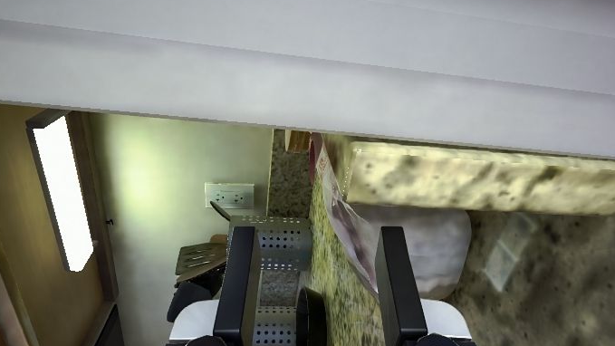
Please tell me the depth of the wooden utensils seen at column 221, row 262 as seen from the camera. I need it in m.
about 0.762 m

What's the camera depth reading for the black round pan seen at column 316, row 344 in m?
about 0.539 m

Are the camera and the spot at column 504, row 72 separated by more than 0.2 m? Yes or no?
no

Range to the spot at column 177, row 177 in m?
about 0.792 m

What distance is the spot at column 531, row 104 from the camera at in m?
about 0.098 m

